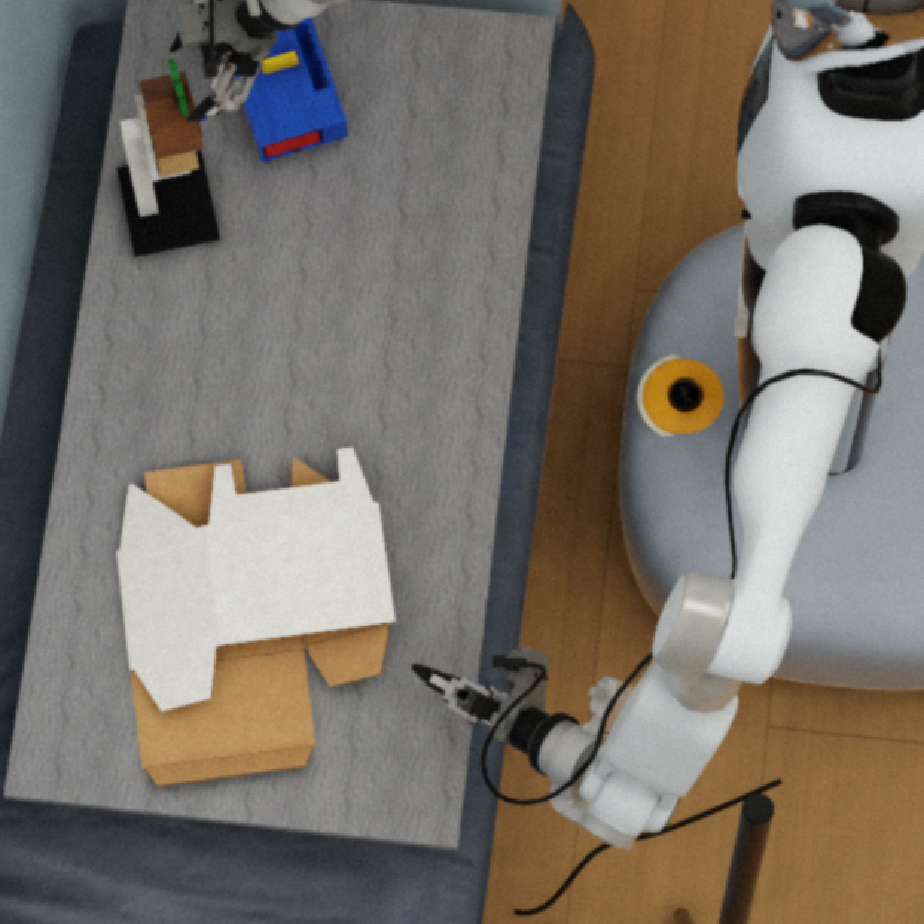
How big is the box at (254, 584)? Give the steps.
Real span ~ 36.1 cm
Endpoints: (238, 460), (278, 770)
Span in the image = sqrt((278 - 238)**2 + (770 - 460)**2) = 313 px
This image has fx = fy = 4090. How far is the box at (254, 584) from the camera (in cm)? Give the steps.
Depth = focal length * real span / span in the image = 4090 * 36.1 / 313 = 471.7 cm
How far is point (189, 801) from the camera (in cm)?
446.7
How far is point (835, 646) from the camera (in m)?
4.825
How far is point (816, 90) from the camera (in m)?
3.967
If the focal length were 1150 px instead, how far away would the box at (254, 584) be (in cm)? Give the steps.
Depth = focal length * real span / span in the image = 1150 * 36.1 / 313 = 132.6 cm
